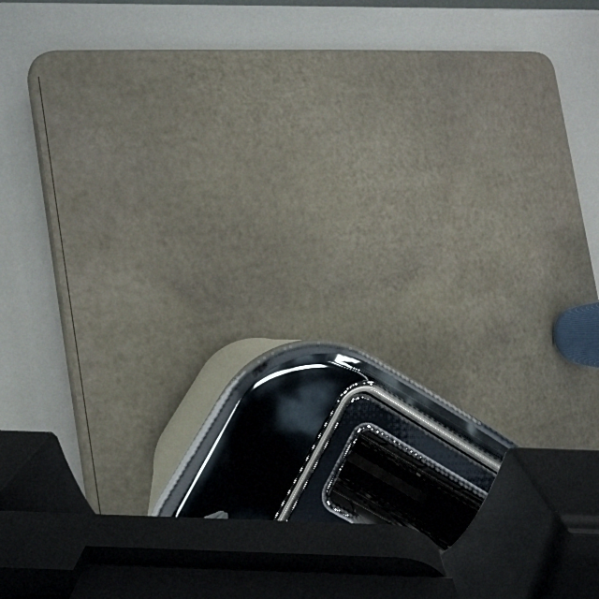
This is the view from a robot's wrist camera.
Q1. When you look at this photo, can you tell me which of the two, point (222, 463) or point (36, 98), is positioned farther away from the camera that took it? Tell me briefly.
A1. Point (36, 98) is more distant.

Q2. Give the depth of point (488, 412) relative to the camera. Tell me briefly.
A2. Depth: 42.2 cm.

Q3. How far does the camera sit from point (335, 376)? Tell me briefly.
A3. I'd say 19.8 cm.

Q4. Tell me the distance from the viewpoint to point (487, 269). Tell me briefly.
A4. Maybe 43.4 cm.

